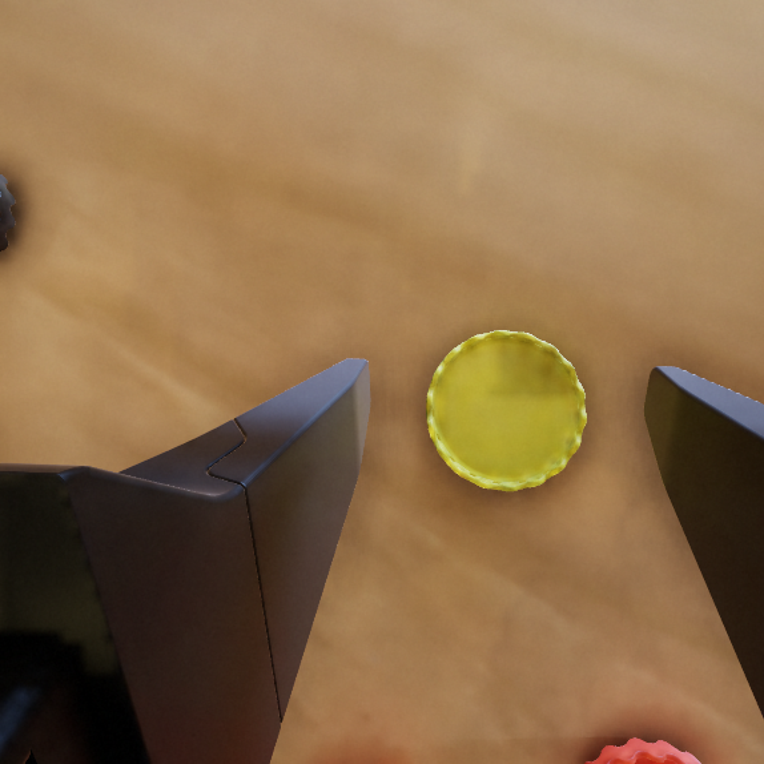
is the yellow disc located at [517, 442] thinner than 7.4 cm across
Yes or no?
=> Yes.
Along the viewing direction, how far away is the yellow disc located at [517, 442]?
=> ~0.116 m.
